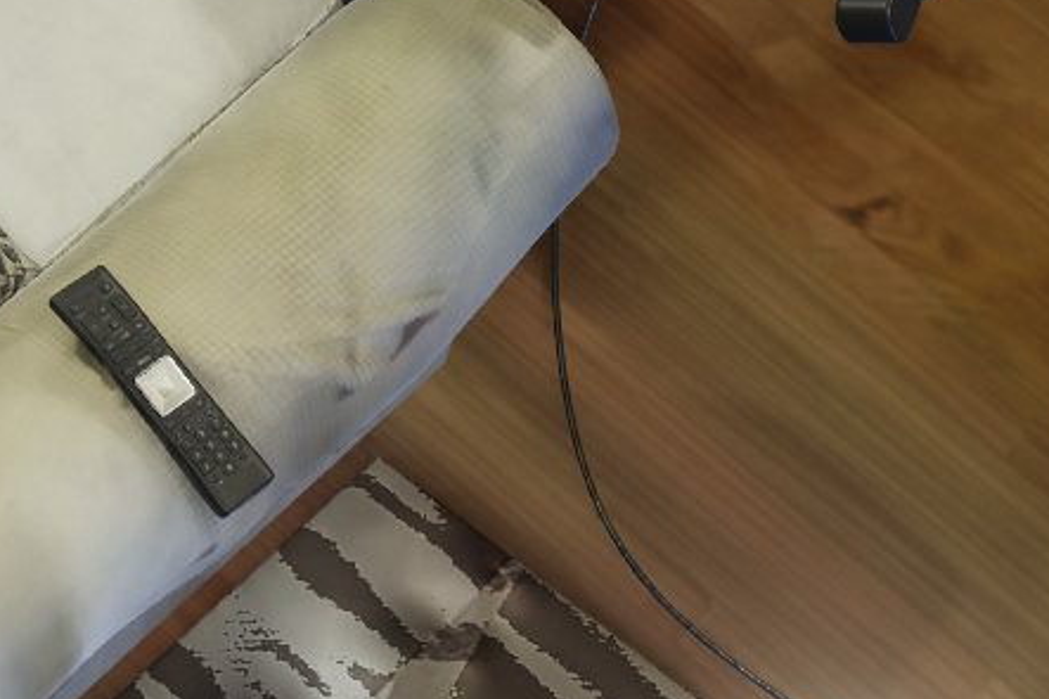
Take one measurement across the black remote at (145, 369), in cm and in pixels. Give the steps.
Actual size ≈ 18.8 cm
Edge pixels: (75, 282), (249, 499)
Size in pixels = √((249 − 75)² + (499 − 282)²) = 278 px
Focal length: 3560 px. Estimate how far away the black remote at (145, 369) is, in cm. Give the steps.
Distance = focal length × actual size / size in pixels = 3560 × 18.8 / 278 = 240.7 cm
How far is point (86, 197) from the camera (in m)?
2.710
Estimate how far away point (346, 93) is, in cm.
256.2
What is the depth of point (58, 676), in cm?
239.4
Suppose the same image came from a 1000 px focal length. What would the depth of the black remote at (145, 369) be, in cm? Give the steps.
Distance = focal length × actual size / size in pixels = 1000 × 18.8 / 278 = 67.6 cm
